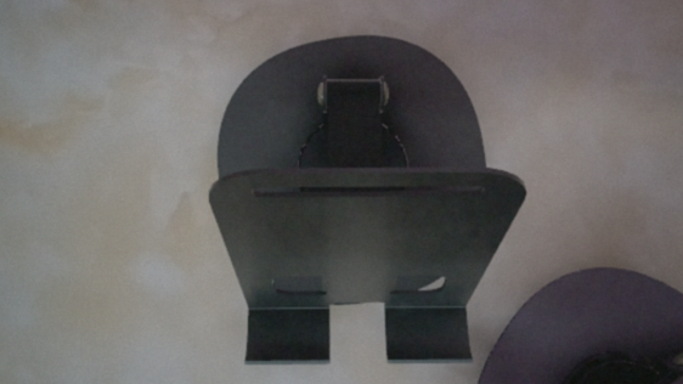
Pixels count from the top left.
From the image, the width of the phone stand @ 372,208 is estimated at 6 cm.
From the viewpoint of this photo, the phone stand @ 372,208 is 14 cm away.
